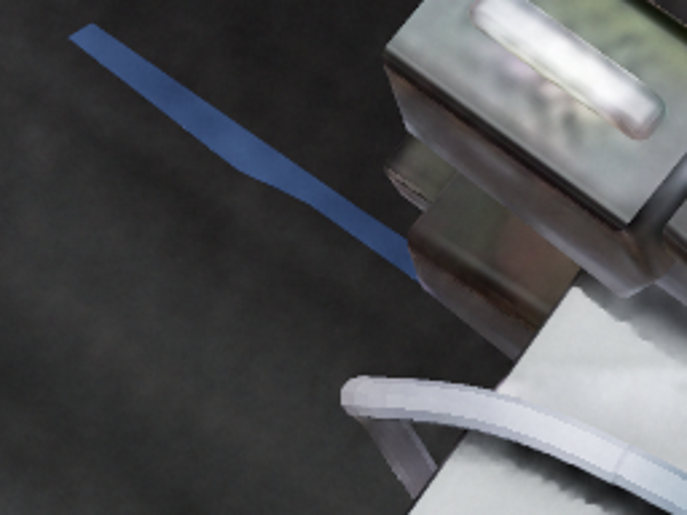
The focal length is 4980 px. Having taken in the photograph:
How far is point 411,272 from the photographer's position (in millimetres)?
1420

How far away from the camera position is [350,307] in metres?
1.420

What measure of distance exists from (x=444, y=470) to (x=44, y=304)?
2.865ft

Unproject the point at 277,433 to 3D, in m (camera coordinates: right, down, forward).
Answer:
(-0.019, 0.050, 1.416)

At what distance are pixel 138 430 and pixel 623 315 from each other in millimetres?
864

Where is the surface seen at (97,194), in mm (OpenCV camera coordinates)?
(-71, -18, 1431)

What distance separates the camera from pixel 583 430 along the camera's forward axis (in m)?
0.539

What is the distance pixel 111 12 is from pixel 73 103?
0.095ft

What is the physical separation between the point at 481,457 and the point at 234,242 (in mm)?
869

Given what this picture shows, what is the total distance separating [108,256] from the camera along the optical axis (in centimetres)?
142.8

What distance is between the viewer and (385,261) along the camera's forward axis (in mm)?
1422

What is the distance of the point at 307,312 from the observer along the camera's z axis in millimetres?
1421

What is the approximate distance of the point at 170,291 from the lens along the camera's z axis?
1425mm

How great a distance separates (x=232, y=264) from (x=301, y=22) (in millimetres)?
73

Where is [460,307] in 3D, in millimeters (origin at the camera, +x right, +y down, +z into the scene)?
(15, 6, 630)

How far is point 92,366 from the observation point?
142.3cm

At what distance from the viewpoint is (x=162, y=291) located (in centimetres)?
142.5
